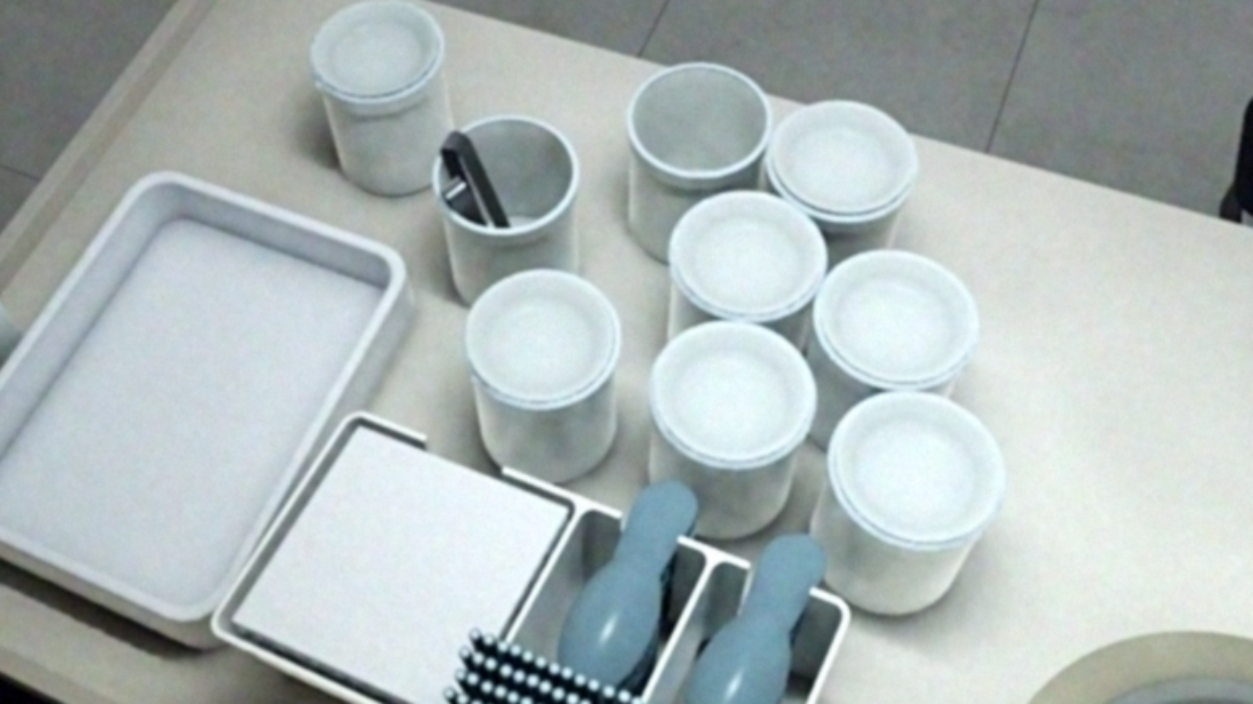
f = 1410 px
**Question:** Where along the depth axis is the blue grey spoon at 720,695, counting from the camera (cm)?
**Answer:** 80.8cm or so.

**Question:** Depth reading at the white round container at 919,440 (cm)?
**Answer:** That's 89.9cm.

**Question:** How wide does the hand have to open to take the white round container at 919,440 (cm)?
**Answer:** It's about 9.9cm across.

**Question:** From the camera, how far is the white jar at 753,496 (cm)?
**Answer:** 93.7cm or so.

